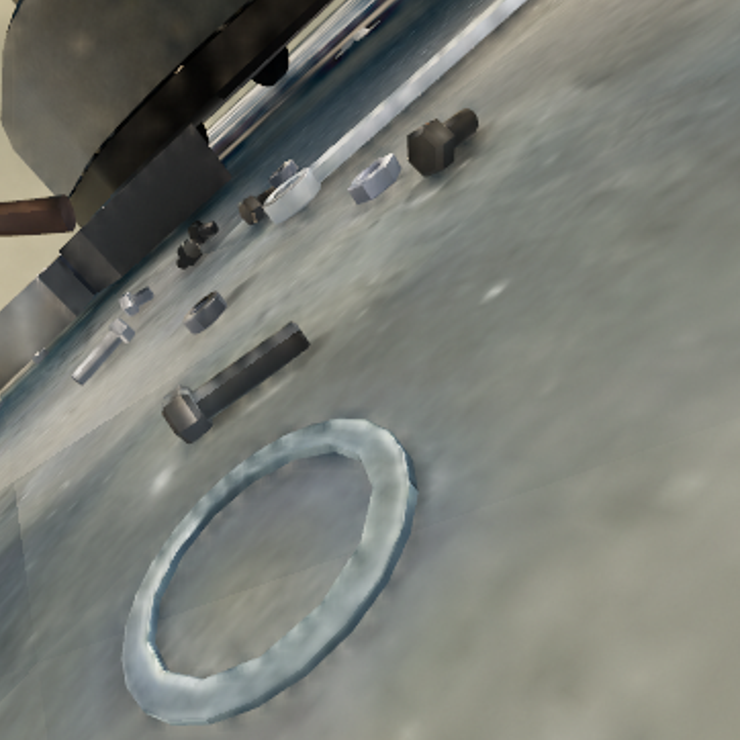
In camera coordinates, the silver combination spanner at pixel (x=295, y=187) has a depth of 8.2 in.
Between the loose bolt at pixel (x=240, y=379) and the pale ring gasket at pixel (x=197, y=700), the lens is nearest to the pale ring gasket.
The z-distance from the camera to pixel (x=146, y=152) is 28.3 in.
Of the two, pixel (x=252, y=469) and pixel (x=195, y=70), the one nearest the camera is pixel (x=252, y=469).
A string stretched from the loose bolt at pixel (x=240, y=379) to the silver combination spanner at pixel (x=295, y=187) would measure 4.6 in.
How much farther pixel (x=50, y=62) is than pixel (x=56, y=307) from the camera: 8.7 in.
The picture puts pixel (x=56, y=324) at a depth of 18.2 in.
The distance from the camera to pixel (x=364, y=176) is 6.6 in.
